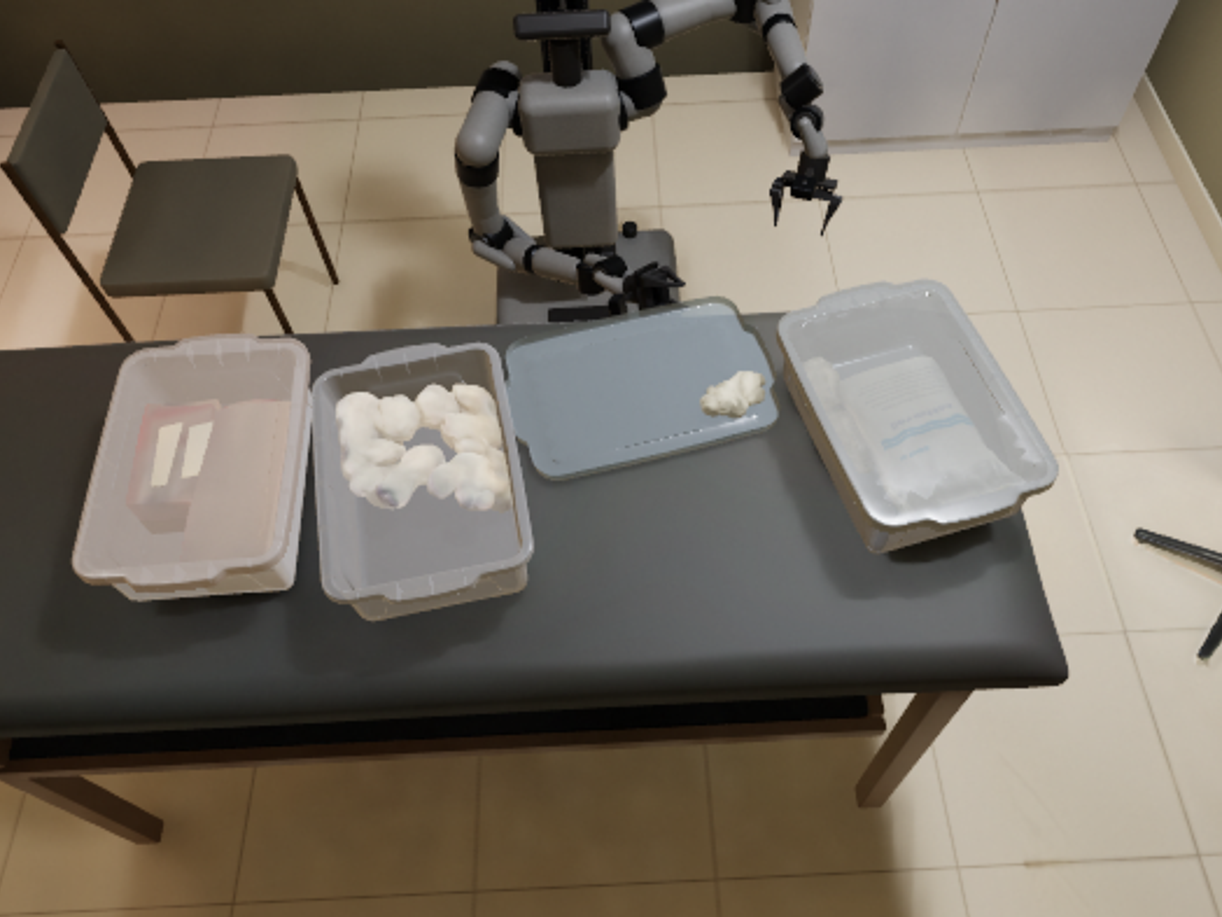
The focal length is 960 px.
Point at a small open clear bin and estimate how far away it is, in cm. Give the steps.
Location: (395, 554)
Endpoints: (315, 496), (519, 462)
Size in pixels = √((519 - 315)² + (496 - 462)²) = 207 px
Real size ≈ 27.6 cm
Distance from the camera = focal length · real size / size in pixels = 960 · 27.6 / 207 = 128.0 cm
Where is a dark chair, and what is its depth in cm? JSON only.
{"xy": [159, 239], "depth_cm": 225.1}
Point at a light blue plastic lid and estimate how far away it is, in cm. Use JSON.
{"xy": [595, 374], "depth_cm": 153.1}
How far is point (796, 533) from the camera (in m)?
1.377
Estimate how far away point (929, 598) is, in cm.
131.9
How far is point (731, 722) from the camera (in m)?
1.512
